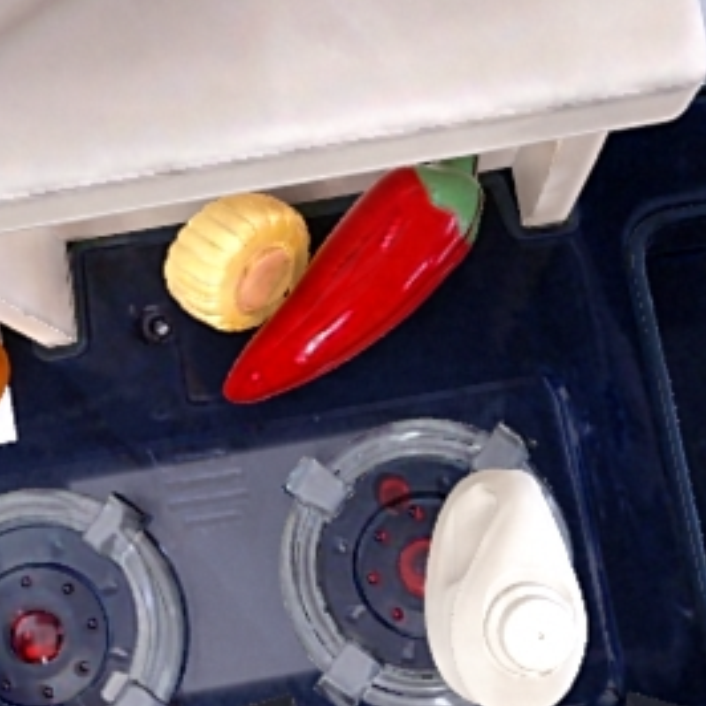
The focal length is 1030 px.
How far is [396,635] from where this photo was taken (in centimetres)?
27.9

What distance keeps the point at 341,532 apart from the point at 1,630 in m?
0.097

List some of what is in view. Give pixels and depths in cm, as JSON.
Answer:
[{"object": "red chili pepper", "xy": [444, 195], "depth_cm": 27.4}, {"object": "yellow ridged toy", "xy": [232, 290], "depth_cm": 27.4}, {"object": "white bottle", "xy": [518, 579], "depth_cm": 19.4}]

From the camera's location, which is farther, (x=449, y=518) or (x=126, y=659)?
(x=126, y=659)

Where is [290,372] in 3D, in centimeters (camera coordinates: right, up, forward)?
(-1.7, -0.6, 28.0)

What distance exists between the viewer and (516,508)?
0.206 meters

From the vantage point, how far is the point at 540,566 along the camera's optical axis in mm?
195

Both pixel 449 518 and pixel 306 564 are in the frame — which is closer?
pixel 449 518

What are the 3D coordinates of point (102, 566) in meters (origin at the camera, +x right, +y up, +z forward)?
(-0.070, -0.060, 0.287)

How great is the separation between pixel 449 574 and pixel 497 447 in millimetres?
63

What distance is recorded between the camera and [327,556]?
0.934 ft

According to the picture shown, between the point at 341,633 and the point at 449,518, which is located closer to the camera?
the point at 449,518

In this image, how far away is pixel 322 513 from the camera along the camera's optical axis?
0.928ft

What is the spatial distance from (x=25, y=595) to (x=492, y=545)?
5.77 inches

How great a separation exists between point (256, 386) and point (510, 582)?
110mm

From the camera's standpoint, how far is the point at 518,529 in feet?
0.658

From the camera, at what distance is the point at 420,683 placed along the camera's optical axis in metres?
0.276

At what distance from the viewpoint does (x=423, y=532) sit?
0.926 ft
